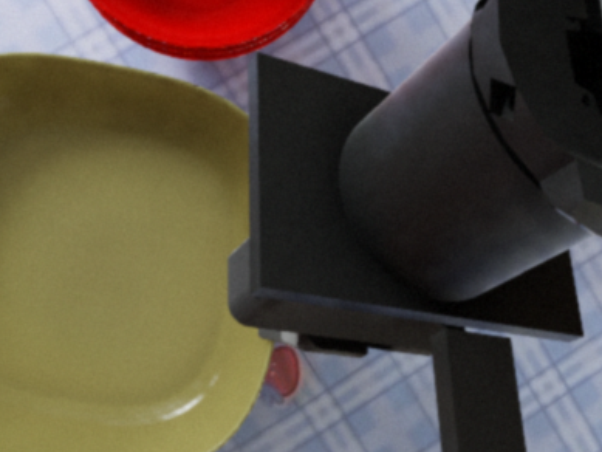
The camera sees the spot at 553,217 at a depth of 17 centimetres.
The camera sees the spot at 530,99 at a depth of 15 centimetres.
The camera sees the spot at 62,446 at a depth of 30 centimetres.
The camera sees the spot at 133,279 at a depth of 32 centimetres.
The camera sees the spot at 293,243 at a depth of 20 centimetres.
The camera sees the spot at 509,64 at a depth of 16 centimetres.
Between the spot at 133,279 and the spot at 331,115, the distance is 13 centimetres.
